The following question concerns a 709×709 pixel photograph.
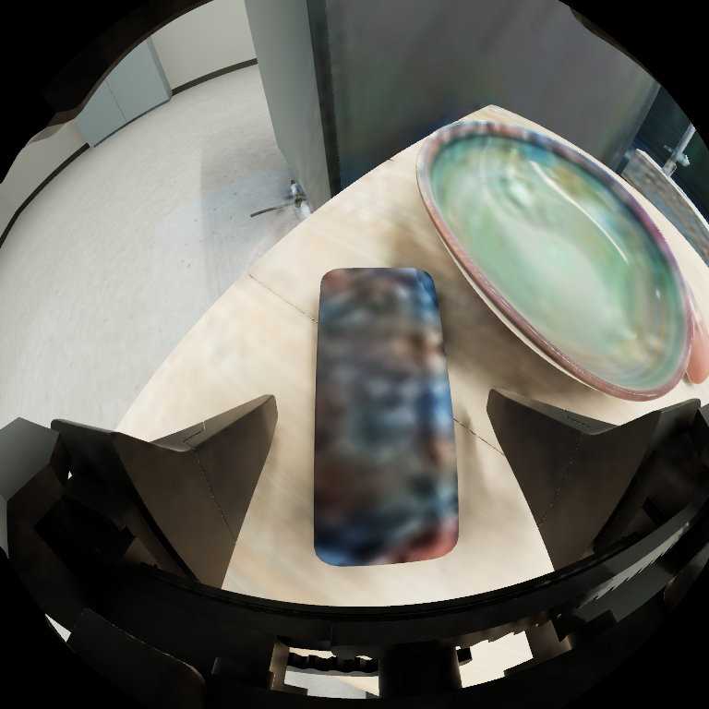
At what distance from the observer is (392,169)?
0.190 metres

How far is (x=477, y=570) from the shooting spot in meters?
0.094

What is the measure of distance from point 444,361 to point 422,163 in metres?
0.099

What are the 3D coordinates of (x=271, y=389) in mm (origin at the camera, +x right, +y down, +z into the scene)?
(-39, 17, 130)

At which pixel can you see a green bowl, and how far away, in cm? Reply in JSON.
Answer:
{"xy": [620, 316], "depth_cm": 12.4}

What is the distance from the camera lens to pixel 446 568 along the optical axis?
0.316ft

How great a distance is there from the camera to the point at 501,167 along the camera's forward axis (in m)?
0.159

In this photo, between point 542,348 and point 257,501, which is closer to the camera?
point 542,348

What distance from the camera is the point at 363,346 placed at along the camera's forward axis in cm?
11.2

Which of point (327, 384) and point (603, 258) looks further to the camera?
point (603, 258)

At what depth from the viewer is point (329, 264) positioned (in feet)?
0.509

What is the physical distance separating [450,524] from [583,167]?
26.9 cm

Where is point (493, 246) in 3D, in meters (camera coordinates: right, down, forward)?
(0.081, -0.063, 0.143)

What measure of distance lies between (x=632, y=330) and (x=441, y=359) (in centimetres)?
14.4

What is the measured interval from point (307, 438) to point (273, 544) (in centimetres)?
5.3

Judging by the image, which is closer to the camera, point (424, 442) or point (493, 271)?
point (424, 442)

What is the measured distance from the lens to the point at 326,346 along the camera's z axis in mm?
112

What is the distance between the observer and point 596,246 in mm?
146
